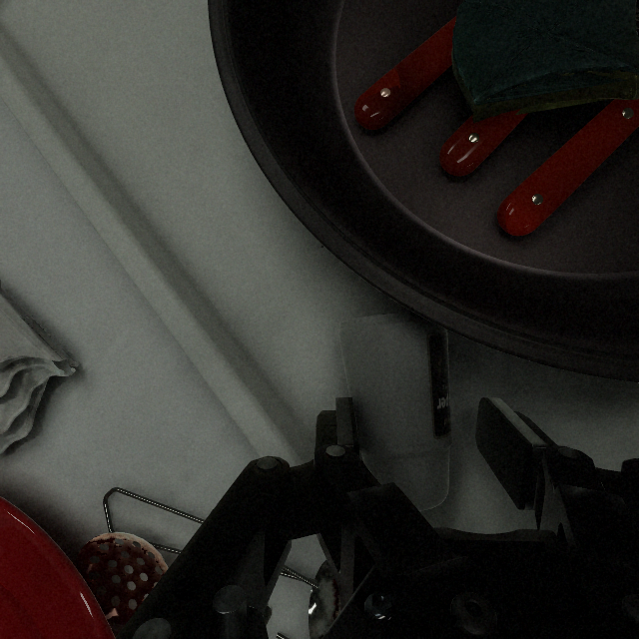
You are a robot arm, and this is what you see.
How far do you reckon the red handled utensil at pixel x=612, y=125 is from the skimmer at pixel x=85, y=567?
I get 297 millimeters.
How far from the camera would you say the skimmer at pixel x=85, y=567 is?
The depth is 188 millimeters.
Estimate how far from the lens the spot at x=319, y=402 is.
About 187 millimeters from the camera.
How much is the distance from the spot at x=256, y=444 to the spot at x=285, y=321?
Just about 58 millimeters.
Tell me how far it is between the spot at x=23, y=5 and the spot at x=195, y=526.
The distance is about 308 millimeters.
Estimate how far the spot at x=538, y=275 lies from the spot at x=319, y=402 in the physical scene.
roughly 109 millimeters
